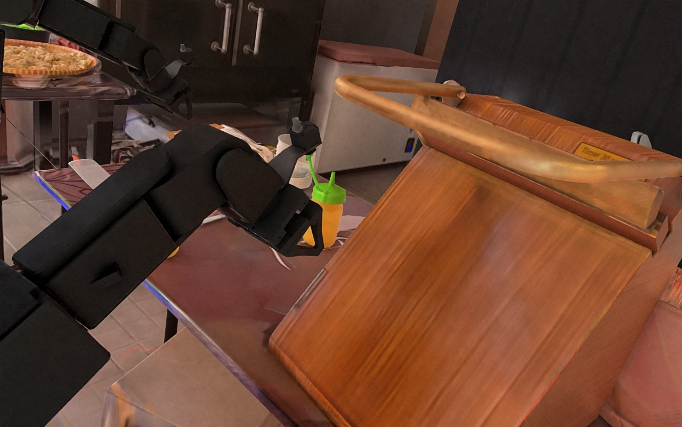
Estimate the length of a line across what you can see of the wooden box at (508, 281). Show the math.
Real size ≈ 36.2 cm
Endpoints: (346, 240), (649, 317)
Apparent size = √((649 - 346)² + (317 - 240)²) = 313 px
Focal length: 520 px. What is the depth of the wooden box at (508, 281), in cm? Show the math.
Depth = focal length · real size / apparent size = 520 · 36.2 / 313 = 60.1 cm
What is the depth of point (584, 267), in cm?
52.7
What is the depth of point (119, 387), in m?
0.934
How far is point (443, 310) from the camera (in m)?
0.579
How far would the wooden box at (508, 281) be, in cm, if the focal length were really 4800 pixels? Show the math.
Depth = focal length · real size / apparent size = 4800 · 36.2 / 313 = 555.1 cm
